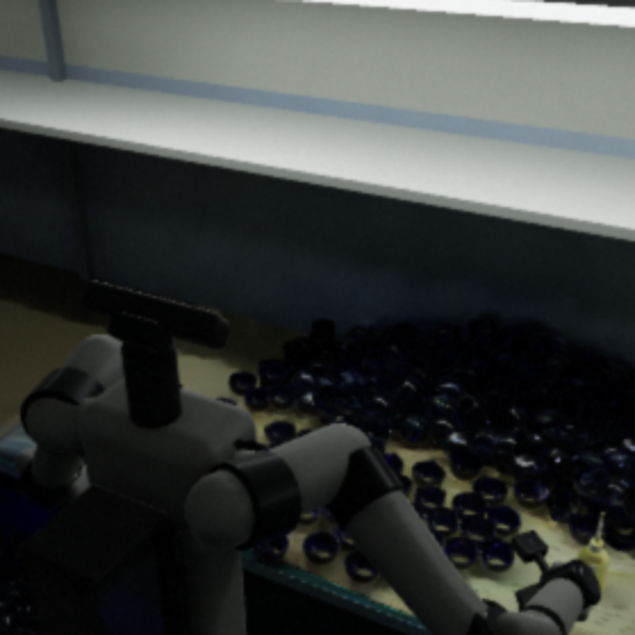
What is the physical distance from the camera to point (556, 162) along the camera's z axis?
1.787 m

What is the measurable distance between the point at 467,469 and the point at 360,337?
406 millimetres

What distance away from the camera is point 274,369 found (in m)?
2.120

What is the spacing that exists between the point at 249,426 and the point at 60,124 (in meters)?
1.243

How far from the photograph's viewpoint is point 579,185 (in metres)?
1.680

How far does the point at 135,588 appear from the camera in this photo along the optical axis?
992 mm

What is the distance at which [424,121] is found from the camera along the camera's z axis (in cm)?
197.2

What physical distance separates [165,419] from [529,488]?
0.987 metres

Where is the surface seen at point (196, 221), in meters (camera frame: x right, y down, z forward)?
(-0.313, -0.242, 2.388)

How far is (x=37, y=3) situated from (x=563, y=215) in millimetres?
1485

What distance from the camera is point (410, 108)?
1974mm

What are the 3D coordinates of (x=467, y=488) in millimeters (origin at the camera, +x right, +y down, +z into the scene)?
(291, 337, 1816)

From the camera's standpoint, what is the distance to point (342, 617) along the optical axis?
2.472 m

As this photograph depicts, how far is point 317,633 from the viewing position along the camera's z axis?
2.421 meters

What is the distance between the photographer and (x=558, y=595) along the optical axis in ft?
3.790

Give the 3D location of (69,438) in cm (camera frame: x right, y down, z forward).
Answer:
(-29.7, 14.5, 109.0)
